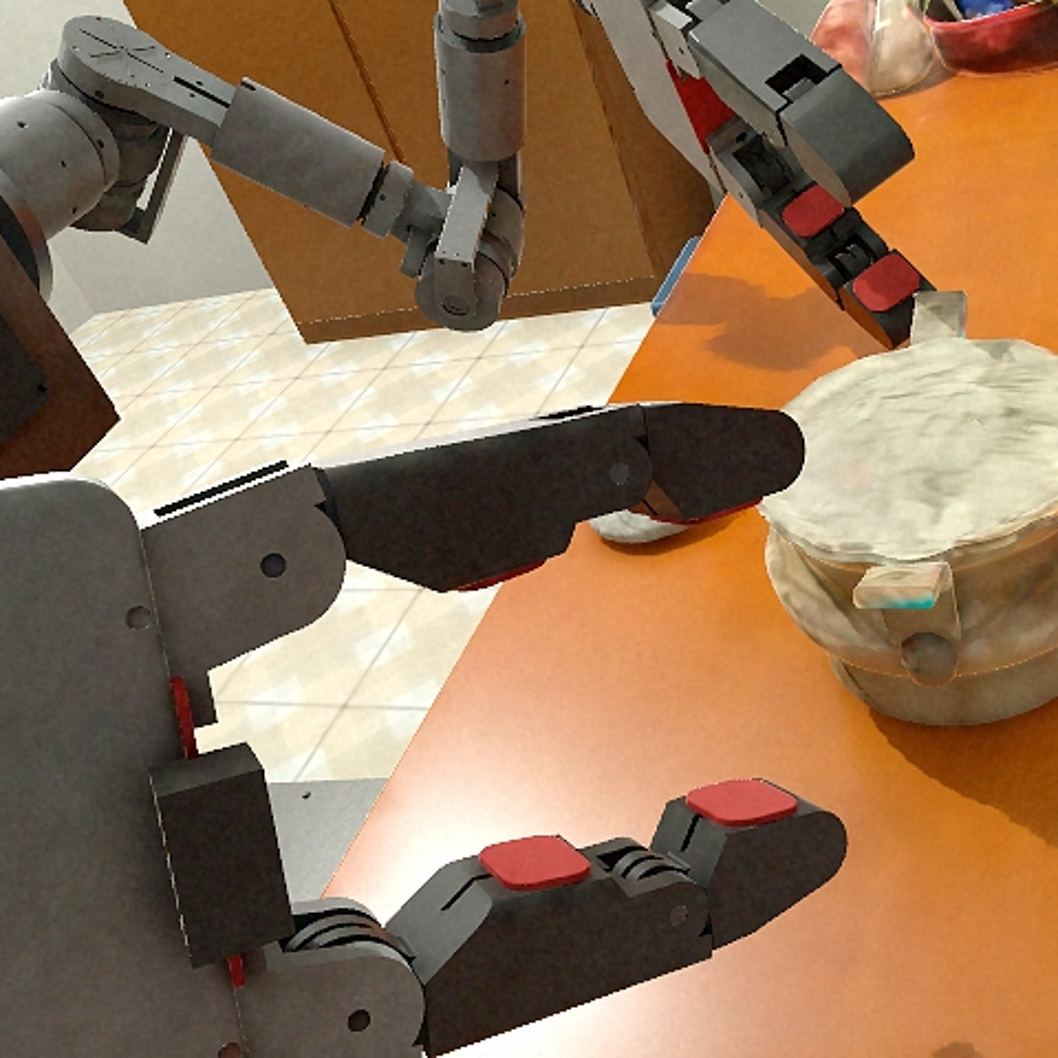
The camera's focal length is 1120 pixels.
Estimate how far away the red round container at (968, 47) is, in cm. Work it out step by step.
Physical size ≈ 5.8 cm
Opposite edges: (998, 13), (1006, 72)
Size in the image = √((1006 - 998)² + (72 - 13)²) = 60 px
Depth = focal length × physical size / size in the image = 1120 × 5.8 / 60 = 108.3 cm
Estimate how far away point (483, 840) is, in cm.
52.7
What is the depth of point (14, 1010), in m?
0.25
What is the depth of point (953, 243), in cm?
87.7
